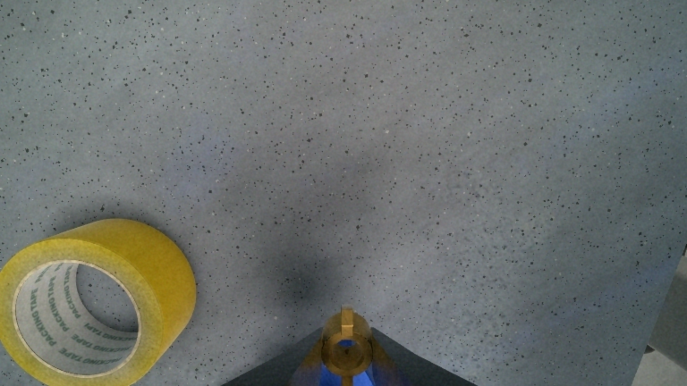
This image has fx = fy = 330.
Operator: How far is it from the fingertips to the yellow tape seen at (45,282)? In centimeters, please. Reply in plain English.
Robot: Close to 21.2 cm.
